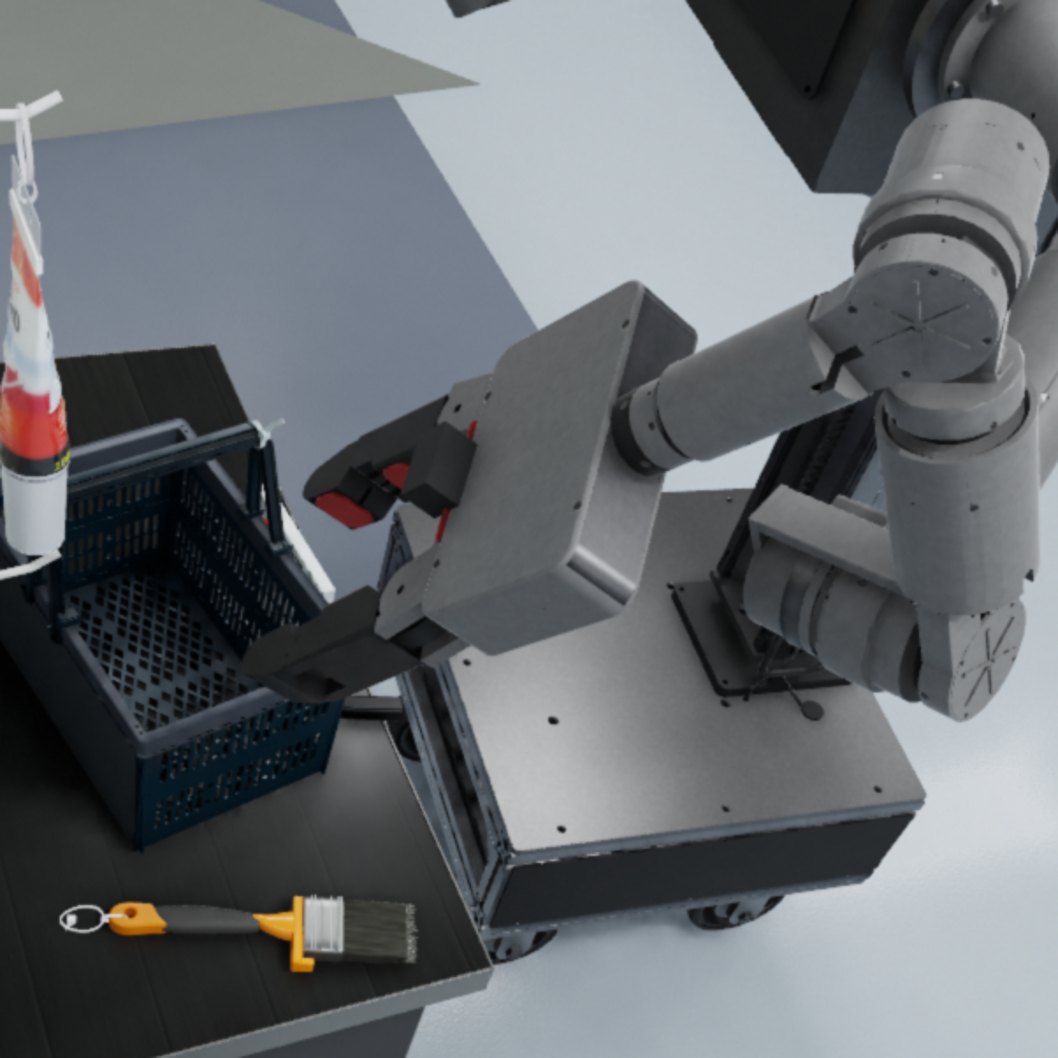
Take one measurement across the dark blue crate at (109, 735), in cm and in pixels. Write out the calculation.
Actual span ~ 32.6 cm
Edge pixels: (114, 436), (206, 820)
Span in the image = sqrt((206 - 114)**2 + (820 - 436)**2) = 395 px
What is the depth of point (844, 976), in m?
2.123
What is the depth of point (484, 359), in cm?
279.3
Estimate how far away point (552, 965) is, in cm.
203.3
